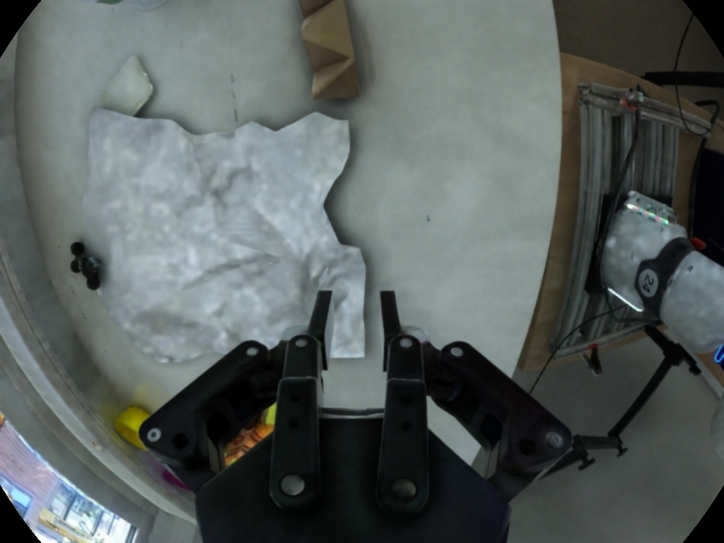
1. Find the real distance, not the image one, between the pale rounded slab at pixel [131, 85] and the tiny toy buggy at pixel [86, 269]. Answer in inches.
5.5 inches
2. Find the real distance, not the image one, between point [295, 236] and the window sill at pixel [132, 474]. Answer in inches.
14.5 inches
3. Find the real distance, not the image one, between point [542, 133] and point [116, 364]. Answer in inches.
16.3 inches
